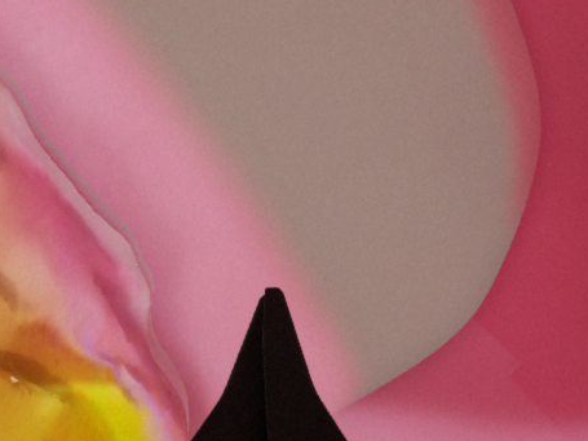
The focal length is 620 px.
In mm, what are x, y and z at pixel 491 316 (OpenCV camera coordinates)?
(75, 37, 228)

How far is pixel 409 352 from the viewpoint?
245 mm

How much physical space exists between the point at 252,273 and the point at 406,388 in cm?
8.2

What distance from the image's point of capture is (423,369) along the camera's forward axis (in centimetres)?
24.6

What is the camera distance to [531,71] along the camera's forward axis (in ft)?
0.607

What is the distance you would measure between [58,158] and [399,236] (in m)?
0.118

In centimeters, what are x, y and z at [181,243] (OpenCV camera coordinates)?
(-3.9, 0.8, 21.5)

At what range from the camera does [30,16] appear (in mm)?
170

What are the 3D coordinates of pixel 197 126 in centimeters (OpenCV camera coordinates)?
(-3.0, -3.0, 19.2)

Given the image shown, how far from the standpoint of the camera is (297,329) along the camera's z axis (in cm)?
23.7

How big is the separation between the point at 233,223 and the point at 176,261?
2.7 centimetres

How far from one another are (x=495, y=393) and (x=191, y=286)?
0.389 ft

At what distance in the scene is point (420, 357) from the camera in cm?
24.7

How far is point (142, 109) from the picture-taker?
18.8cm

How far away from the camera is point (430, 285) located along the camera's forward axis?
0.228 m

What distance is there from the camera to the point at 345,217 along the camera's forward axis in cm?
21.1
